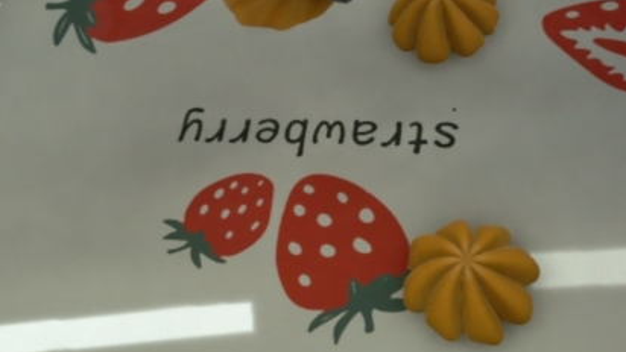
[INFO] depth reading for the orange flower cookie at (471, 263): 30.4 centimeters.
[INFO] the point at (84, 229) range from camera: 35.8 centimeters.
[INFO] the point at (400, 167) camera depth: 34.8 centimeters.
